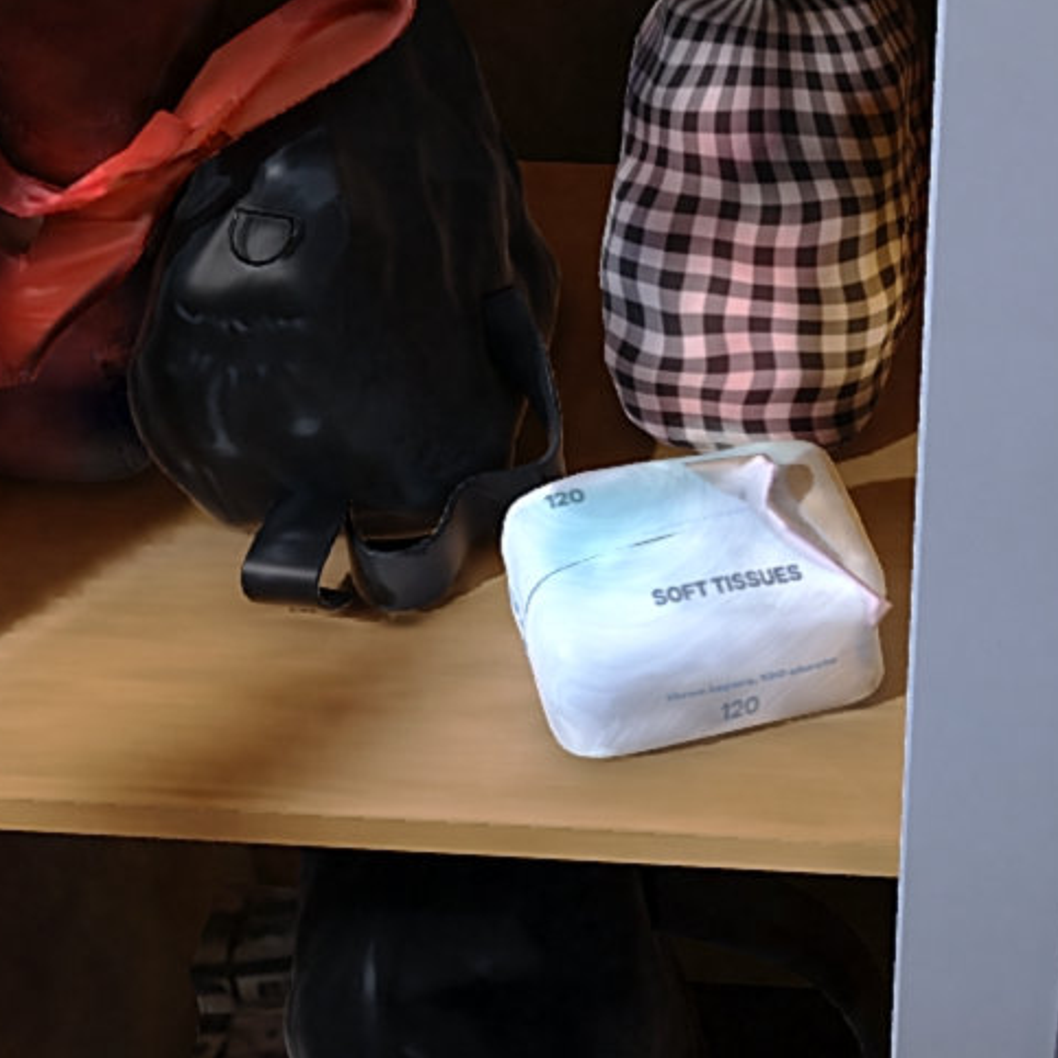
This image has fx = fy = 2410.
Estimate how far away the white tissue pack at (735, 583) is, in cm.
95.5
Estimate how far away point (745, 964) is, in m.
1.730
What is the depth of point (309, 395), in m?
0.980
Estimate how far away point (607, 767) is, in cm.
96.1
